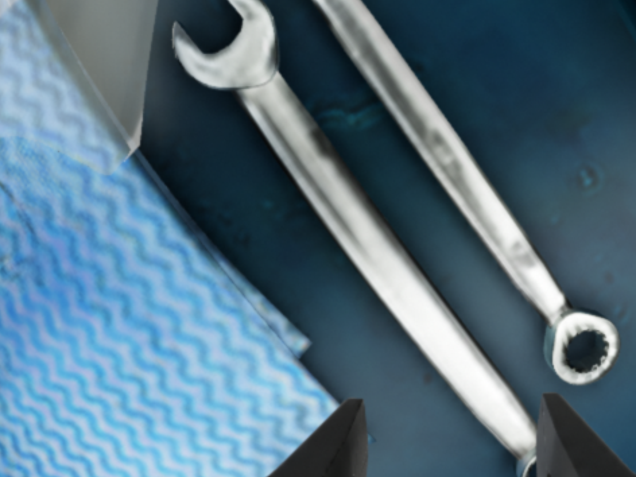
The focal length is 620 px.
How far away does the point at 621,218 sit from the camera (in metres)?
0.167

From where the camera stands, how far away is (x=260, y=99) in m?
0.156

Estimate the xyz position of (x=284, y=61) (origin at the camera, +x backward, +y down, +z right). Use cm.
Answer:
(-16.0, -4.6, -1.0)

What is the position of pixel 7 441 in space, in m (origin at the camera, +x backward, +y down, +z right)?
(-0.179, 0.066, -0.102)

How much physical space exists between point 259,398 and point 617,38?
145mm

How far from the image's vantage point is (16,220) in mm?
160

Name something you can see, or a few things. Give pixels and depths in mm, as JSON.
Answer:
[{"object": "silver combination wrench", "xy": [301, 162], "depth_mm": 159}]

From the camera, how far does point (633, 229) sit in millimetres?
167

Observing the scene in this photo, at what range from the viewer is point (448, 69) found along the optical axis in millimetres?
159

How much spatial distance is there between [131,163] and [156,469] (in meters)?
0.092

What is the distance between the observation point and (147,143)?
165 mm

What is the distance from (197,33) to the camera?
158 millimetres

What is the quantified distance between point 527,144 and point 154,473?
0.487 ft

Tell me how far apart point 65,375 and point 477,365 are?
0.119 m

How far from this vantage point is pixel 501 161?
0.164 metres
